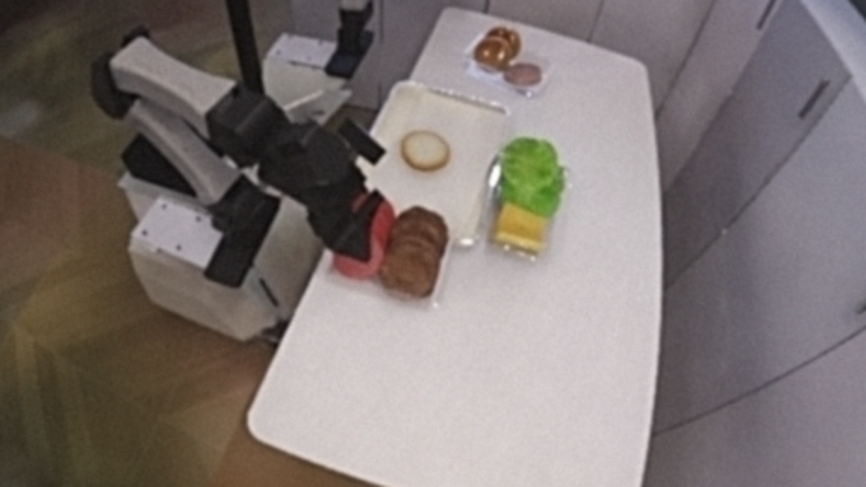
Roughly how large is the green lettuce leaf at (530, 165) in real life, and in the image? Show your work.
True size ≈ 10.2 cm
Edges: (502, 165), (558, 165)
Apparent size = 558 - 502 = 56 px
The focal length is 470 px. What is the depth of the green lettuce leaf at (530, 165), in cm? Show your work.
Distance = focal length × true size / apparent size = 470 × 10.2 / 56 = 85.6 cm
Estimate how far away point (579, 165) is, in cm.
92.0
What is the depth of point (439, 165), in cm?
87.8
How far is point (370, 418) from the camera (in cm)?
63.7
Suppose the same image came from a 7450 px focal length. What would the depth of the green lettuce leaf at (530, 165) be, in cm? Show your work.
Distance = focal length × true size / apparent size = 7450 × 10.2 / 56 = 1357.0 cm
